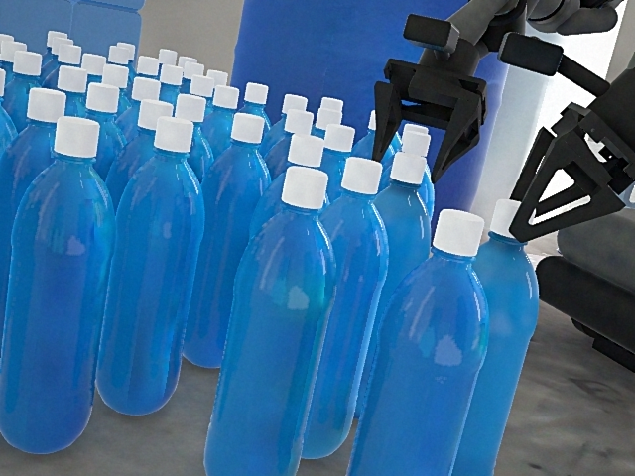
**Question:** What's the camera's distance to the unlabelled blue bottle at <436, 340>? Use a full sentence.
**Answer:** The camera is 54.7 cm from the unlabelled blue bottle at <436, 340>.

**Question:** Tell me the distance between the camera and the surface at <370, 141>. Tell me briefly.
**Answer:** Close to 114.0 cm.

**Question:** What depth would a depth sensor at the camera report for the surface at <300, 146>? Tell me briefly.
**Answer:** It's roughly 75.4 cm from the lens.

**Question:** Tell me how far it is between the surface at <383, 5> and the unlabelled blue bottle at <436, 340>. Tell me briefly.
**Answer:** That's roughly 92.2 cm.

